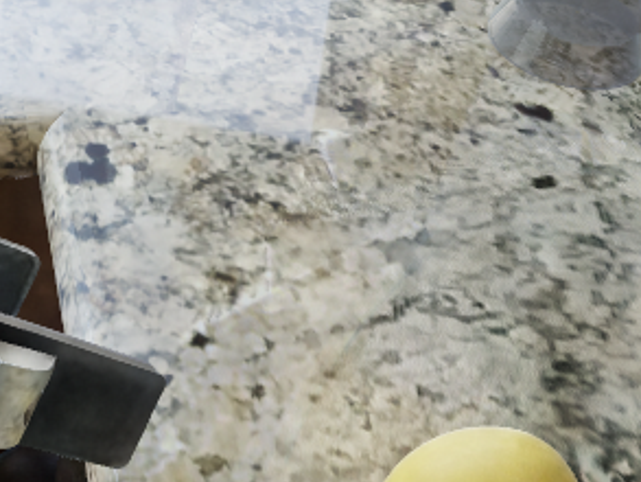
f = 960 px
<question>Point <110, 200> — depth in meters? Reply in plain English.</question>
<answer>Point <110, 200> appears at a camera distance of 0.398 m.</answer>
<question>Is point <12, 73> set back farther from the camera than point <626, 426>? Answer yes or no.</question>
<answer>yes</answer>
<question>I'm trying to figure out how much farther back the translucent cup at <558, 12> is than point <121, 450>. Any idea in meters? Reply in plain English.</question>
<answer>Depth-wise, the translucent cup at <558, 12> exceeds point <121, 450> by 0.295 m.</answer>
